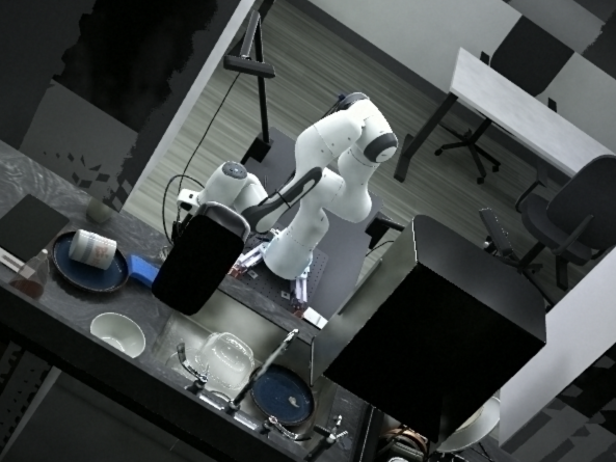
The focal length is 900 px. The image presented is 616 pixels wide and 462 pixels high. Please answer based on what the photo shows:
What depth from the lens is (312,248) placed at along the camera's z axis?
2893 millimetres

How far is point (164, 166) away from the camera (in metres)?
4.468

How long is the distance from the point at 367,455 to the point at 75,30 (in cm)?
128.1

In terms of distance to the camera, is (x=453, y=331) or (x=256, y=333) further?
(x=256, y=333)

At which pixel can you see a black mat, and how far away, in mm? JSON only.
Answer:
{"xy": [29, 223], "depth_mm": 2403}

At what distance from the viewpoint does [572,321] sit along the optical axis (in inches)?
80.28

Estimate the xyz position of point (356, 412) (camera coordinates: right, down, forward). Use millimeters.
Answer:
(140, 521, 2564)

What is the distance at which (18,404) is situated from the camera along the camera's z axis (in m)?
2.255

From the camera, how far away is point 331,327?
6.808ft

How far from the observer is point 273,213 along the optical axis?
2.415 m

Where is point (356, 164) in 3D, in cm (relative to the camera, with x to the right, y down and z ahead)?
(14.5, -19.7, 264.9)

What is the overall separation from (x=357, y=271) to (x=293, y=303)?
17.95 inches

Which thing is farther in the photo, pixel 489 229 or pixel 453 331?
pixel 489 229

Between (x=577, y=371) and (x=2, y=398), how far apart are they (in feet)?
4.565

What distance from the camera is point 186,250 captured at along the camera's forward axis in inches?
75.21

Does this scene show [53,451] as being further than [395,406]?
Yes

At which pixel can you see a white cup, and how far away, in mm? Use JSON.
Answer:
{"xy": [85, 253], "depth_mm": 2350}

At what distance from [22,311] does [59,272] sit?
9.08 inches

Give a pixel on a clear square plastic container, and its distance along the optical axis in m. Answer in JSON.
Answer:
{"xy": [231, 371], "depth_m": 2.554}

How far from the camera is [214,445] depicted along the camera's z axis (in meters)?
2.192
